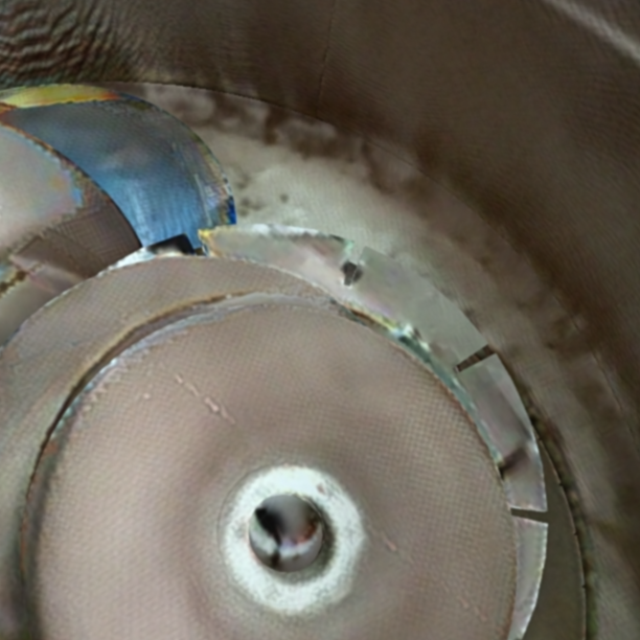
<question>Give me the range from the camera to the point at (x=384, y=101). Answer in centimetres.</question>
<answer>22.6</answer>
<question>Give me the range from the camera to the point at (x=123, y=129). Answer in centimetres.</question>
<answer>23.1</answer>
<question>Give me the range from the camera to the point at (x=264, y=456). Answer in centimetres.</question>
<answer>16.9</answer>
